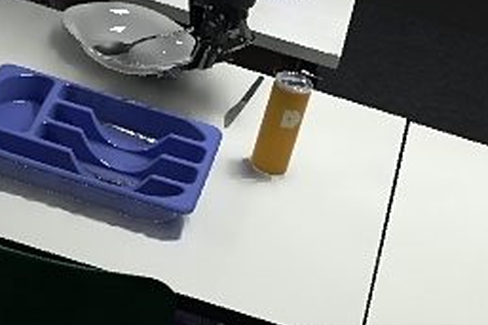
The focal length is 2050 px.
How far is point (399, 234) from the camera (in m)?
2.995
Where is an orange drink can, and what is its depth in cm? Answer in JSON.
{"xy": [281, 147], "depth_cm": 302.4}
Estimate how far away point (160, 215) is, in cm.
284.5
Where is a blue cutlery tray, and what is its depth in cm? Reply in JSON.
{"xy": [61, 132], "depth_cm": 293.1}
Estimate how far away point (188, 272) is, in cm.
275.8
